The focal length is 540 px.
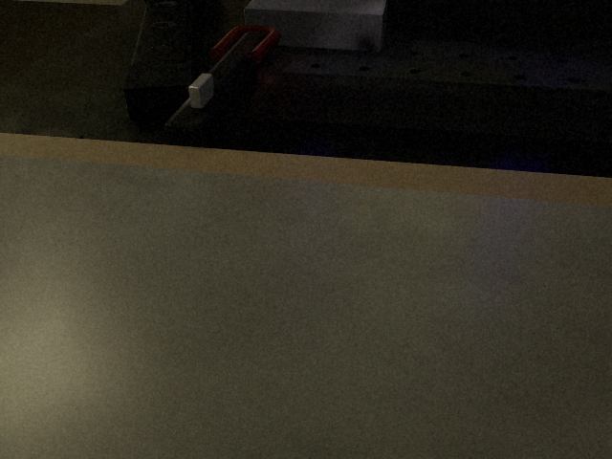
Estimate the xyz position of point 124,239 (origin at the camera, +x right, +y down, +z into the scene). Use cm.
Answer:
(-5.7, 0.3, 16.8)

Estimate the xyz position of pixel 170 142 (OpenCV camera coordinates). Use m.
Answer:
(-0.055, -0.035, 0.216)

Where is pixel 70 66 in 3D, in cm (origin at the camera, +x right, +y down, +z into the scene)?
(-15.2, -10.5, 34.5)

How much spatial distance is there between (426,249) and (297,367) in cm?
5.8

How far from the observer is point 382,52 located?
288 millimetres

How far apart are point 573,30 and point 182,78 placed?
0.708 ft

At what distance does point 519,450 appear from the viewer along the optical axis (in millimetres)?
112

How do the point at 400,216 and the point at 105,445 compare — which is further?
the point at 400,216

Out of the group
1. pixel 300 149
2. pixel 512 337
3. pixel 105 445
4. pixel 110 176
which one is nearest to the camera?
pixel 105 445

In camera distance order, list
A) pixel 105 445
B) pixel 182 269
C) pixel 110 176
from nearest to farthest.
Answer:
1. pixel 105 445
2. pixel 182 269
3. pixel 110 176

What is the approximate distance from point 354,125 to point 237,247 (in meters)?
0.136

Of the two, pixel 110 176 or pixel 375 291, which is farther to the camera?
pixel 110 176

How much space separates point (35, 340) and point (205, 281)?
0.148ft

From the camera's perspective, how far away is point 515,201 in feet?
0.598

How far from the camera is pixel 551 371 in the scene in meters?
0.128

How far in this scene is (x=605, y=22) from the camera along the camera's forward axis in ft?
0.958

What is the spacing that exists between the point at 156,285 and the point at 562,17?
26.7 cm

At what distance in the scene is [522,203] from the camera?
0.595 feet

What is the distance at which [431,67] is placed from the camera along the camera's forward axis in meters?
0.271

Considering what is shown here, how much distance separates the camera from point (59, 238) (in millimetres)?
169

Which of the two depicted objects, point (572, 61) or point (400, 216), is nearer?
point (400, 216)

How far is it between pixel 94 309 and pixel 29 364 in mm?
21

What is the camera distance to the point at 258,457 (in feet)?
0.365
